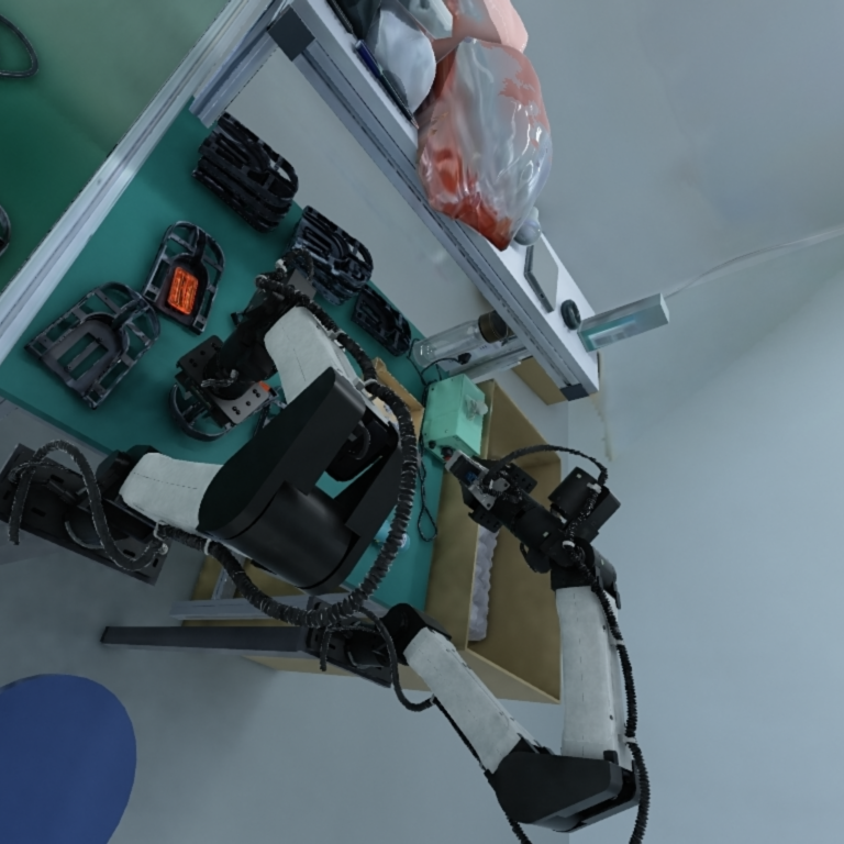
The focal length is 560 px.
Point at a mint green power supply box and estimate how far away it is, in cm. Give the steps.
Position in the image: (448, 431)
Edge pixels: (424, 415), (482, 420)
Apparent span = √((482 − 424)² + (420 − 415)²) = 58 px
Physical span ≈ 12.3 cm
Distance from the camera = focal length × physical span / apparent span = 560 × 12.3 / 58 = 118.8 cm
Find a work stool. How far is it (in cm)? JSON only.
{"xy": [26, 736], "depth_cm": 87.4}
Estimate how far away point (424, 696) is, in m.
2.286
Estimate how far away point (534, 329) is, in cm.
93.9
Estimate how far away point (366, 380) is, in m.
0.398
